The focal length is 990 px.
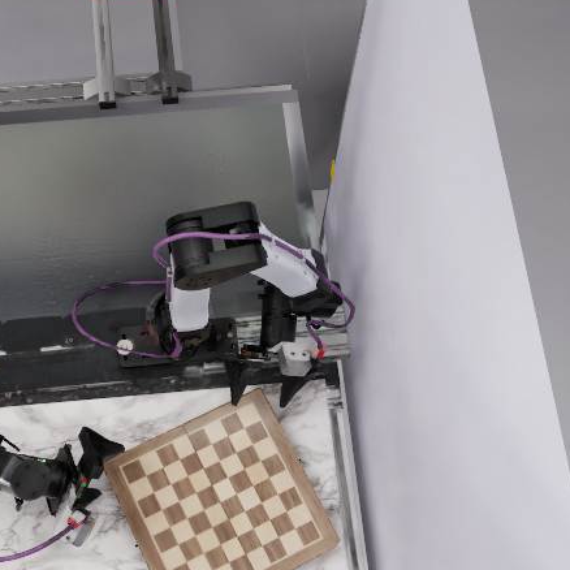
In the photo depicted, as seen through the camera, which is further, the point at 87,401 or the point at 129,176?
the point at 129,176

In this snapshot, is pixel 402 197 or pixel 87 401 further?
pixel 87 401

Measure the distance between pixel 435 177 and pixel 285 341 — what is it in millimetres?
585

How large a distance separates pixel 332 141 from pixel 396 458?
2.350 ft

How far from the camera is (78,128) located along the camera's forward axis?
1850mm

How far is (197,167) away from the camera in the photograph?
1.831 m

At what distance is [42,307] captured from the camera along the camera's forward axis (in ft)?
5.633

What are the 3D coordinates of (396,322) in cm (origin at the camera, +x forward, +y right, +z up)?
(129.6, 14.6, -4.9)

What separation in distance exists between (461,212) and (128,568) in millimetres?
909

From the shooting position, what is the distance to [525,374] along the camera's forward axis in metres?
0.797

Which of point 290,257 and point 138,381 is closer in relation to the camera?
point 290,257

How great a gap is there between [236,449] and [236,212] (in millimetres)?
465

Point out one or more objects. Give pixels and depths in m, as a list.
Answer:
- wooden chess board (244, 474): 1.599 m

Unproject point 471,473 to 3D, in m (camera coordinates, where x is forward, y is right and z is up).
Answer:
(0.983, 0.188, -0.189)

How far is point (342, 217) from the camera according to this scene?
1.682 m

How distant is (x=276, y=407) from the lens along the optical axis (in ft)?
5.478

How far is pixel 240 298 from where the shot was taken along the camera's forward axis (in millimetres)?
1739

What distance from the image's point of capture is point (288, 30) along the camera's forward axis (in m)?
1.955
